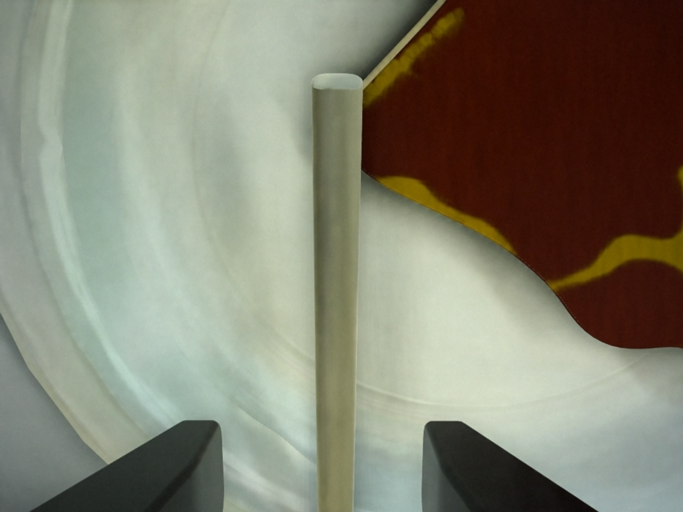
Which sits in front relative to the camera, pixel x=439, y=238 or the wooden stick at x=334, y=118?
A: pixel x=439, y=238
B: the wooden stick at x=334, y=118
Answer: B: the wooden stick at x=334, y=118
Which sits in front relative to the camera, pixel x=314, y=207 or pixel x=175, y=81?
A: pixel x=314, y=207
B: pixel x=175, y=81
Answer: A: pixel x=314, y=207
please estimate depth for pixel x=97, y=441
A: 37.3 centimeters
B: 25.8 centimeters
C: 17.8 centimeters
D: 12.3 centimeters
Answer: D: 12.3 centimeters
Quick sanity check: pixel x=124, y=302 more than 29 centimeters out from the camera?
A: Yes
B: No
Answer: B: No
